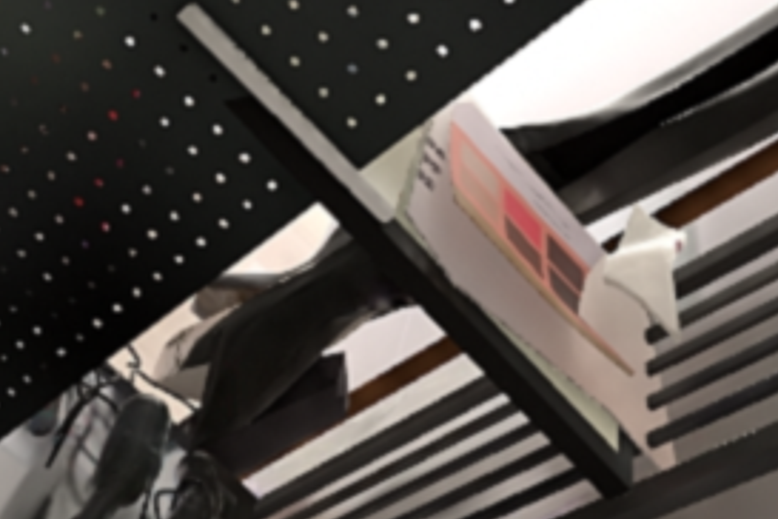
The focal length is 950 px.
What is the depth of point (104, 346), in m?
0.843
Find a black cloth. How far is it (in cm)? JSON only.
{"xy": [260, 346], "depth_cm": 124.6}
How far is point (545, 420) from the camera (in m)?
0.769
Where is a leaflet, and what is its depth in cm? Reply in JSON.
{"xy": [551, 246], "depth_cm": 89.0}
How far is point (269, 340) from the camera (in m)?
1.241
